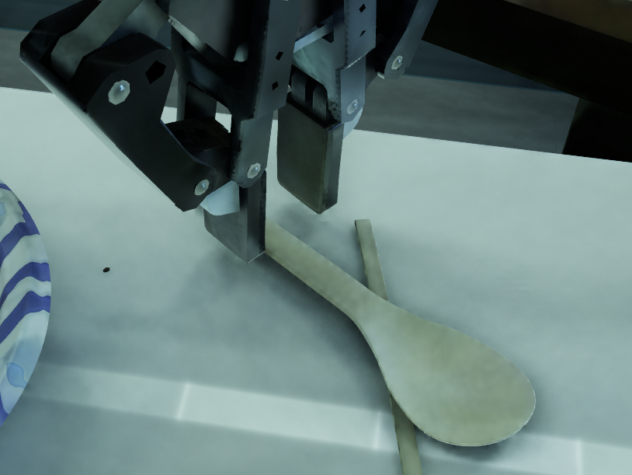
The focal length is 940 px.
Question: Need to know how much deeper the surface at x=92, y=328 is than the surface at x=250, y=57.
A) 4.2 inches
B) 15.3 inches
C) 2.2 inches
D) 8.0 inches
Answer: C

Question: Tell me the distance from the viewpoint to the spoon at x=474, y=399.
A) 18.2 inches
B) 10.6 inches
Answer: B

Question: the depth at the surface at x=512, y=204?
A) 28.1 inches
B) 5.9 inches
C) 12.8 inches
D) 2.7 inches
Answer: C

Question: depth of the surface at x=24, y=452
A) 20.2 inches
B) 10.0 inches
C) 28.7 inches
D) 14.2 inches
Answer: B

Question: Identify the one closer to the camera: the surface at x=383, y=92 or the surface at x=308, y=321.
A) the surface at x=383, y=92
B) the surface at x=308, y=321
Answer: B

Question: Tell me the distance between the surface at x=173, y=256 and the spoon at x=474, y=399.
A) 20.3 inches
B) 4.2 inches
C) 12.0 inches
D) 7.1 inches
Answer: B

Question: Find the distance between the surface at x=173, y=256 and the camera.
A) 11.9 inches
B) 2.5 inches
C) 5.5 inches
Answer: A

